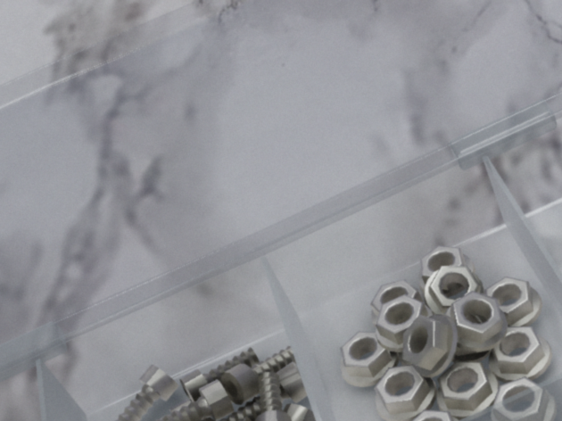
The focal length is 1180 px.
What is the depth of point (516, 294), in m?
0.23
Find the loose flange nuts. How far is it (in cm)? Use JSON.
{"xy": [476, 332], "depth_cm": 21.9}
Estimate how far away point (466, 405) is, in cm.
21.8
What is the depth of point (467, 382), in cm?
22.4
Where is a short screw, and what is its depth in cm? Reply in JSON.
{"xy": [163, 387], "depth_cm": 24.1}
